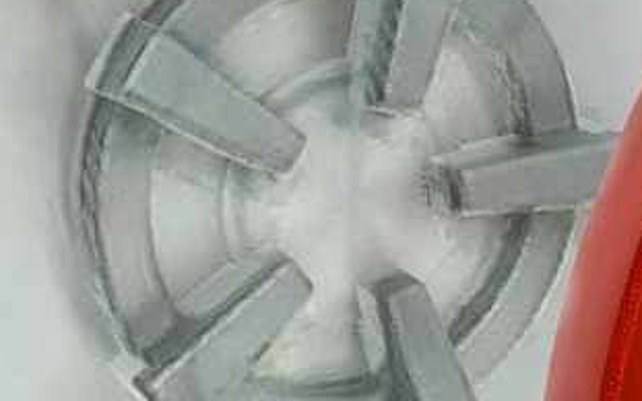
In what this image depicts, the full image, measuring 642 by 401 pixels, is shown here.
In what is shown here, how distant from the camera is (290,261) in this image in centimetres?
38.9

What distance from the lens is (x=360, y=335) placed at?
1.393ft

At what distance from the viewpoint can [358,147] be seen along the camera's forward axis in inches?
16.06

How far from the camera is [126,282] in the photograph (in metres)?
0.387

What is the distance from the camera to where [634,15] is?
1.447ft

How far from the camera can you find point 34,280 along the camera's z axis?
1.267 feet

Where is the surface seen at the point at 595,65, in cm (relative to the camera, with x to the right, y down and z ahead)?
(7.1, -3.5, 43.9)

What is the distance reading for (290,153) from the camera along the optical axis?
38.3 cm

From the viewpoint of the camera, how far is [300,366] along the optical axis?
0.419 metres

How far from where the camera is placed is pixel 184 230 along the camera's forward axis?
399mm
